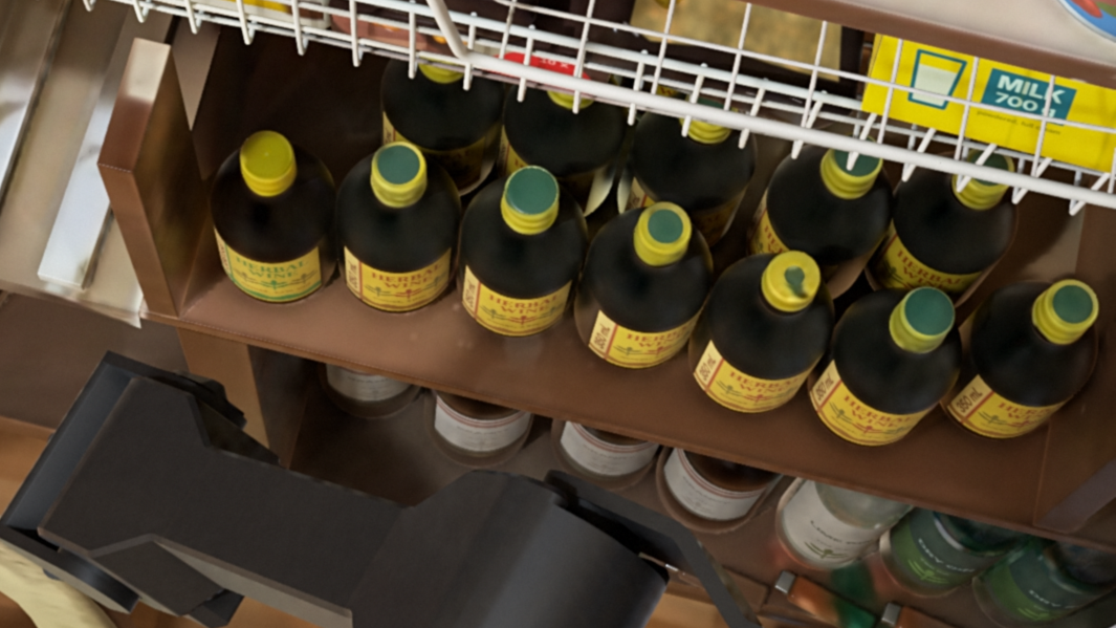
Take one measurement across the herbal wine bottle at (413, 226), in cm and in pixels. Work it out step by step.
True size: about 6.6 cm
Edges: (335, 226), (459, 226)
Size in pixels = 459 - 335 = 124 px
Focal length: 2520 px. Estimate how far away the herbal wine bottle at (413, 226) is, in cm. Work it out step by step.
Depth = focal length * true size / size in pixels = 2520 * 6.6 / 124 = 134.1 cm
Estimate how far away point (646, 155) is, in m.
1.332
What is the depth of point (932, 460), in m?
1.398
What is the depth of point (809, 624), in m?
1.909
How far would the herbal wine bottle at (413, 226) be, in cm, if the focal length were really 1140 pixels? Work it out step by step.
Depth = focal length * true size / size in pixels = 1140 * 6.6 / 124 = 60.7 cm
